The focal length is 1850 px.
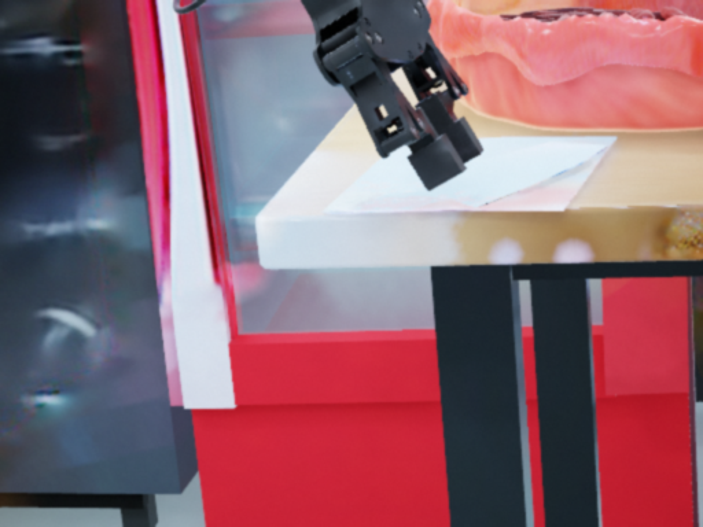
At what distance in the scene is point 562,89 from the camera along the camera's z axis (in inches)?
36.75

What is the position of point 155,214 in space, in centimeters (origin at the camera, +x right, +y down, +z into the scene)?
(-20.9, -5.2, 197.8)

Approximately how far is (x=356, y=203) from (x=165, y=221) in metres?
1.159

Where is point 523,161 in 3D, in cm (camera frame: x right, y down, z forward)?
(8.2, -4.8, 87.7)

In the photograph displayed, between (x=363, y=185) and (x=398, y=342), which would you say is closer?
(x=363, y=185)

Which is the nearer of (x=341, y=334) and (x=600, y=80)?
(x=600, y=80)

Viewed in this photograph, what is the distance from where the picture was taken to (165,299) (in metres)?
2.008

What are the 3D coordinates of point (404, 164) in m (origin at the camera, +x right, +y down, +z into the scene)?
(0.026, -0.048, 0.899)

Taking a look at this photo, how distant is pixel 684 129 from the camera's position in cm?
92.2

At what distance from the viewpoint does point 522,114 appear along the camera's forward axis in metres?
0.958

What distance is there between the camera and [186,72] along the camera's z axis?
1.910 m

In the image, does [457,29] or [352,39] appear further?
[457,29]

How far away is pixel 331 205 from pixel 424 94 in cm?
6.7

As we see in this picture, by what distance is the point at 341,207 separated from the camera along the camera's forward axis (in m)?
0.833

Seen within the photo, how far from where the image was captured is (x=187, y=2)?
189.7 cm

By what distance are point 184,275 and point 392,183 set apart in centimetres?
113.2

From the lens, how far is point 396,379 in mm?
1975

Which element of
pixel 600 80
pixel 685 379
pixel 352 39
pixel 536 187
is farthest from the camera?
pixel 685 379

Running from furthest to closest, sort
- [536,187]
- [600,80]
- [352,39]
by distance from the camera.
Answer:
[600,80] > [536,187] > [352,39]

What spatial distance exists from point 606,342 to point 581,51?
1.004 m

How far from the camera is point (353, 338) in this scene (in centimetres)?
197.9

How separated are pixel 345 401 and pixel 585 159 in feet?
3.782

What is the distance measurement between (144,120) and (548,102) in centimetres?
105.6
